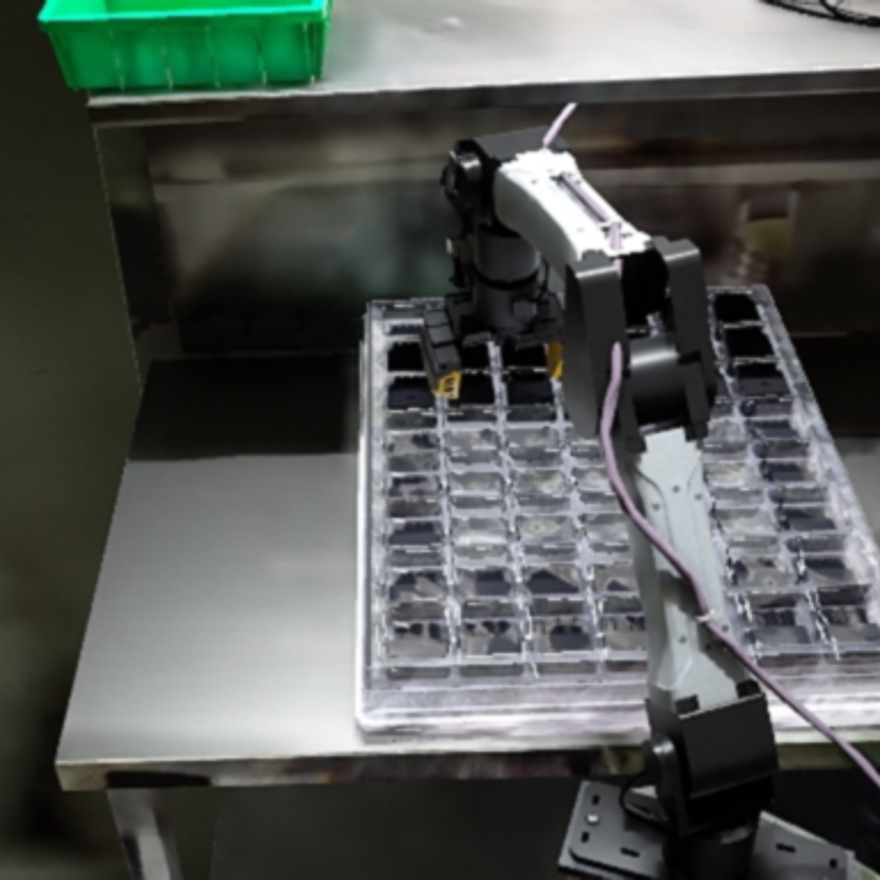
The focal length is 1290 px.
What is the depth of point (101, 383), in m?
2.84
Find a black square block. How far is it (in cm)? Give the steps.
Position in the image: (771, 381)
Endpoints: (735, 379), (785, 379)
Size in pixels = 785 - 735 = 50 px
Physical size ~ 4.9 cm
Distance from the camera = focal length * physical size / size in pixels = 1290 * 4.9 / 50 = 126.4 cm
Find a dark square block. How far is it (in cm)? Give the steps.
Position in the image: (521, 388)
Endpoints: (504, 388), (551, 388)
Size in pixels = 551 - 504 = 47 px
Physical size ~ 4.7 cm
Distance from the camera = focal length * physical size / size in pixels = 1290 * 4.7 / 47 = 129.0 cm
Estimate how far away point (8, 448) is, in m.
2.67
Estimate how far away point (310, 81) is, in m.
1.11
